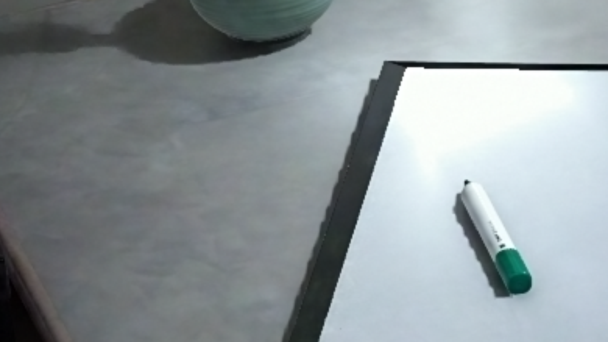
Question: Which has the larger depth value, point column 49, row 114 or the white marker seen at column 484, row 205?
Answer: point column 49, row 114

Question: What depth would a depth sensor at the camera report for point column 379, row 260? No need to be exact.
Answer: 1.7 meters

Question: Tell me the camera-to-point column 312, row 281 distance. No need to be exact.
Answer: 1.7 meters

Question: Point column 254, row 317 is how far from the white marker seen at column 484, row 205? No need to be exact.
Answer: 0.2 meters

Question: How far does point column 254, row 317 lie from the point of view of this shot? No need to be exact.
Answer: 1.6 meters

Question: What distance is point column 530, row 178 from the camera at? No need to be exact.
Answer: 1.8 meters

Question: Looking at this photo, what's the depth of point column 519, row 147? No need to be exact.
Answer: 1.8 meters

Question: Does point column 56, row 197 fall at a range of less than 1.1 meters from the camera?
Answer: no

